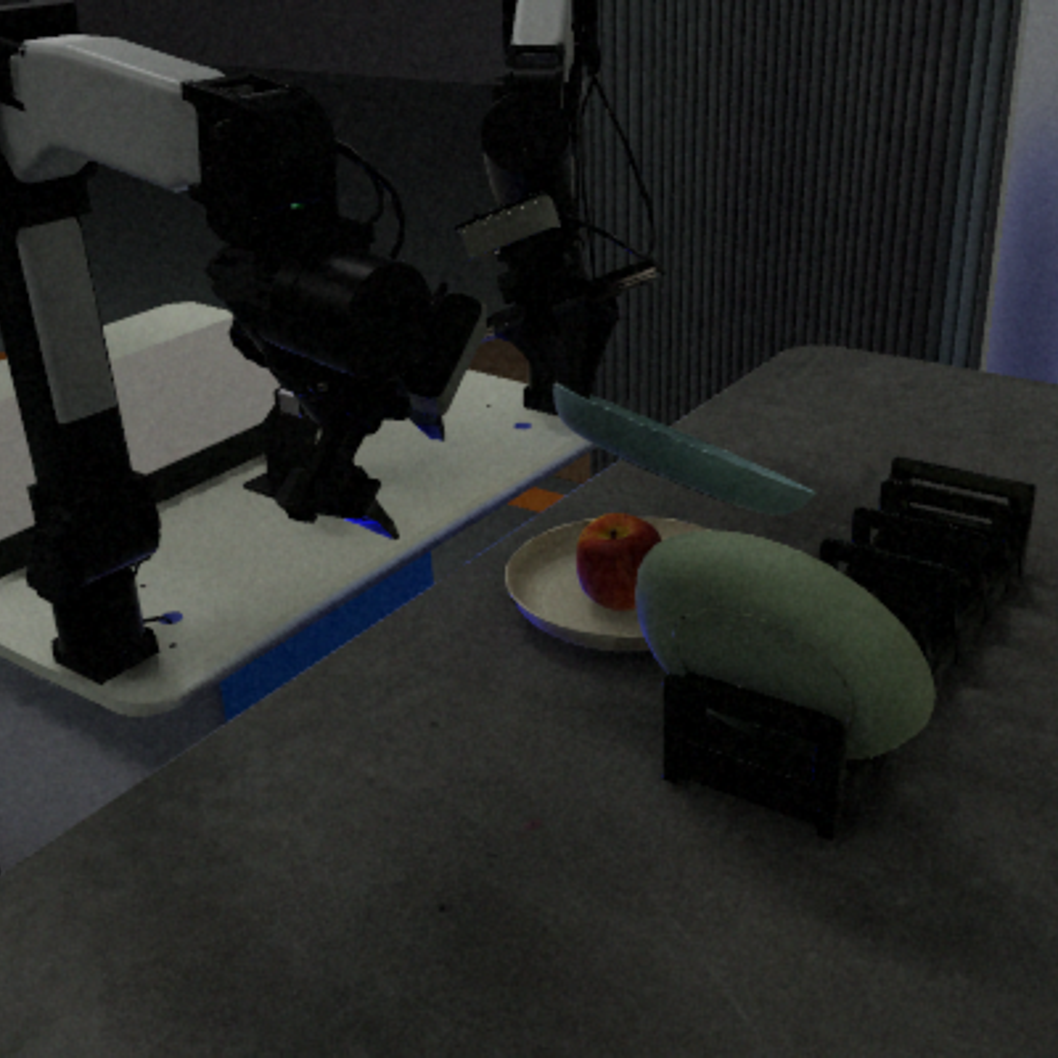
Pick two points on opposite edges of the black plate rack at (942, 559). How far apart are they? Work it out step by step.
Real size ≈ 12.7 cm
Edge pixels: (880, 497), (996, 598)
Apparent size = √((996 - 880)² + (598 - 497)²) = 154 px
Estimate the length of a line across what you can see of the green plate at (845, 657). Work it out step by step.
Real size ≈ 18.7 cm
Edge pixels: (640, 568), (933, 706)
Apparent size = √((933 - 640)² + (706 - 568)²) = 324 px
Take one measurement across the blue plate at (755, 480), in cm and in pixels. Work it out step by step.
Real size ≈ 17.6 cm
Edge pixels: (555, 406), (799, 507)
Apparent size = √((799 - 555)² + (507 - 406)²) = 264 px
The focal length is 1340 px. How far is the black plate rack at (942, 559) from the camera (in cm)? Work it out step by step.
Depth = focal length × real size / apparent size = 1340 × 12.7 / 154 = 110.5 cm
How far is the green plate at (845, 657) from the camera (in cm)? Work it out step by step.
Depth = focal length × real size / apparent size = 1340 × 18.7 / 324 = 77.3 cm
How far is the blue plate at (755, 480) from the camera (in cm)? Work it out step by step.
Depth = focal length × real size / apparent size = 1340 × 17.6 / 264 = 89.3 cm
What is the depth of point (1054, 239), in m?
2.07
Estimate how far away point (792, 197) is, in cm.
241.5
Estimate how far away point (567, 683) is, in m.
0.97
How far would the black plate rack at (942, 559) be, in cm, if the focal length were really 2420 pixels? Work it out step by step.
Depth = focal length × real size / apparent size = 2420 × 12.7 / 154 = 199.6 cm
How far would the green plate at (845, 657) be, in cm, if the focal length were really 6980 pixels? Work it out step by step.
Depth = focal length × real size / apparent size = 6980 × 18.7 / 324 = 402.9 cm
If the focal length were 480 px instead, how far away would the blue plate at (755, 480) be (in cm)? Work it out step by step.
Depth = focal length × real size / apparent size = 480 × 17.6 / 264 = 32.0 cm
